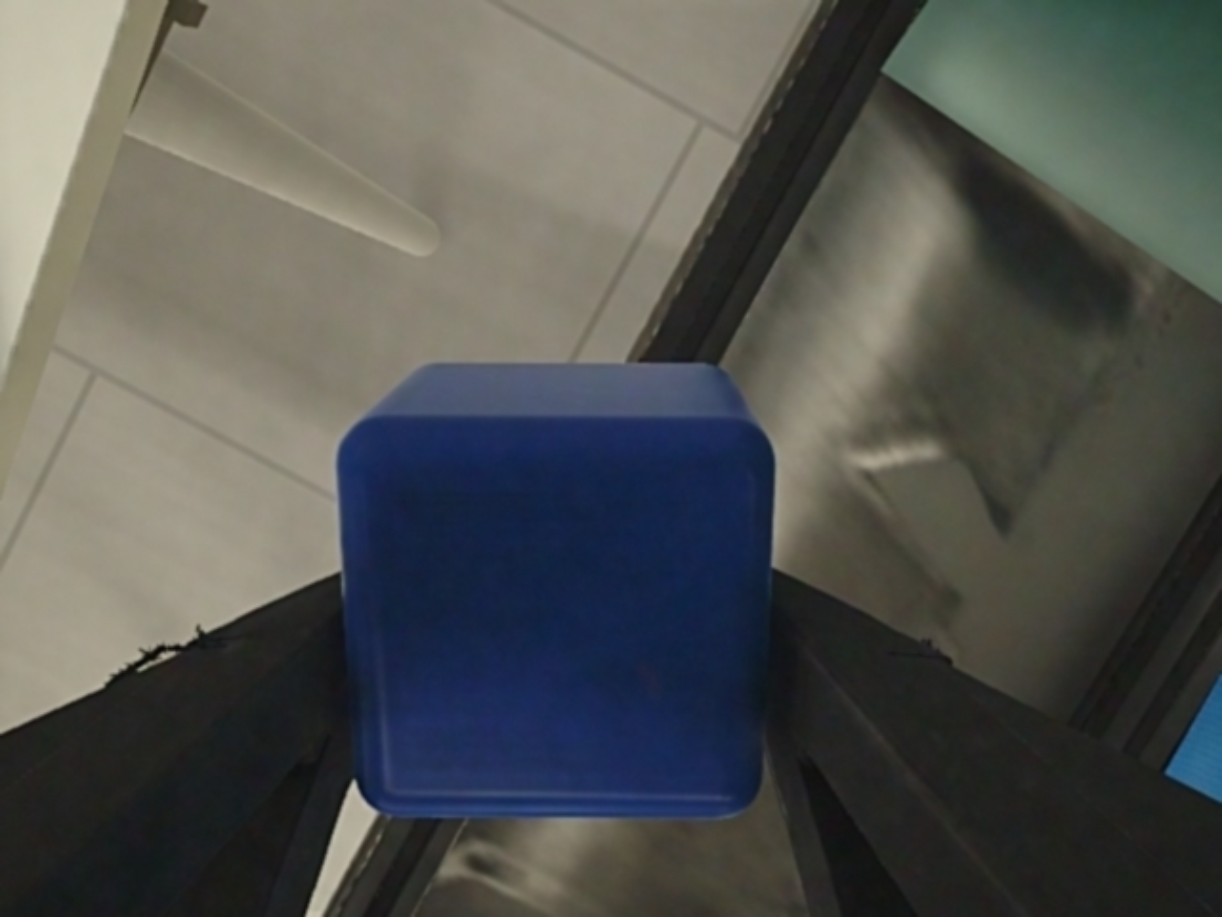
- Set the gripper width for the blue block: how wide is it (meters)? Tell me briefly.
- About 0.040 meters, judging by the image.
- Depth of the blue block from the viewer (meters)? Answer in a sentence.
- The depth is 0.099 meters.
